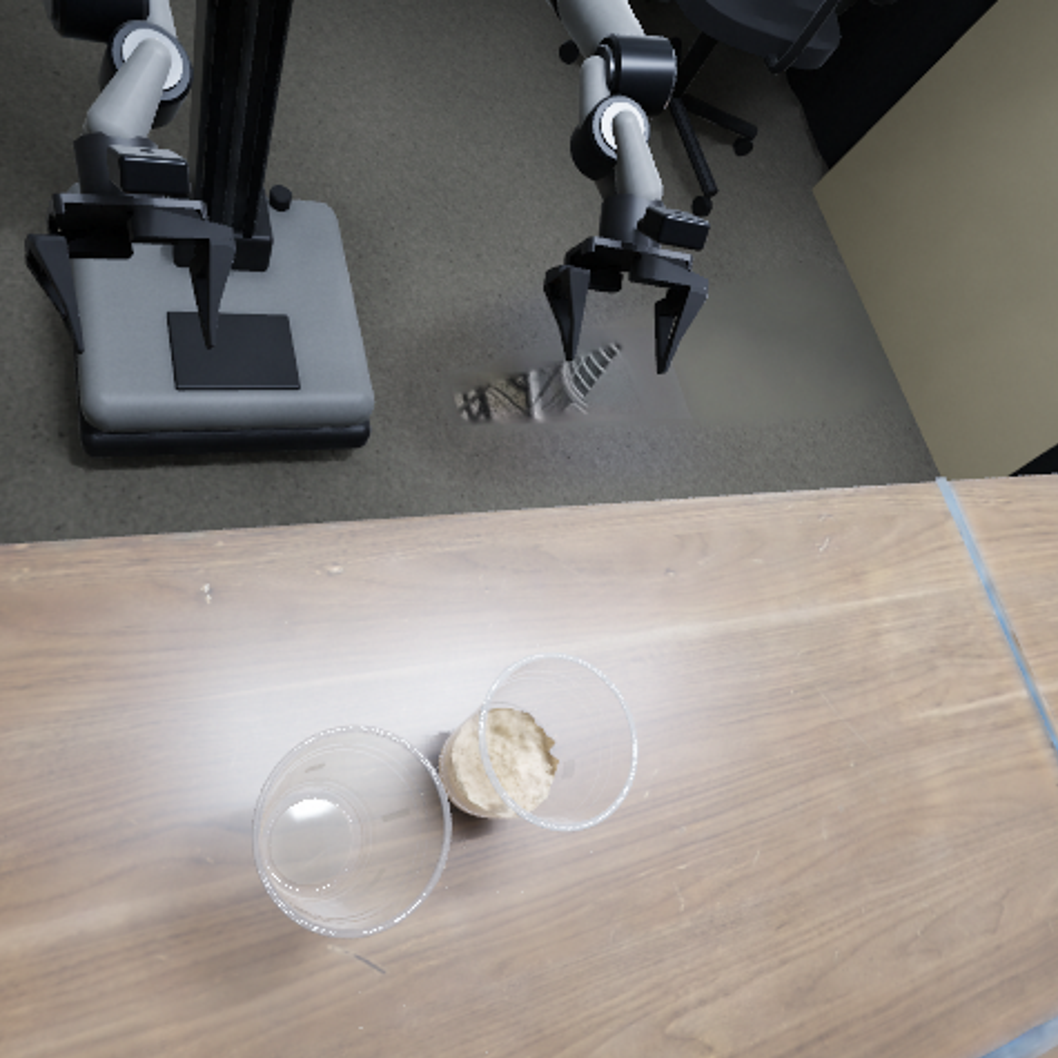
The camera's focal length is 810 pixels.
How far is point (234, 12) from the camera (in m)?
1.008
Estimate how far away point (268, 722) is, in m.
0.505
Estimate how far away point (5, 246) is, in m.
1.498
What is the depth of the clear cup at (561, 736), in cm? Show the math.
True size ≈ 10.3 cm
Endpoints: (496, 817), (609, 679)
Size in the image = √((609 - 496)² + (817 - 679)²) = 178 px
Distance = focal length × true size / size in the image = 810 × 10.3 / 178 = 46.9 cm
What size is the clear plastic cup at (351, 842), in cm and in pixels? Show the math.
True size ≈ 9.4 cm
Endpoints: (351, 724), (351, 937)
Size in the image = 937 - 724 = 213 px
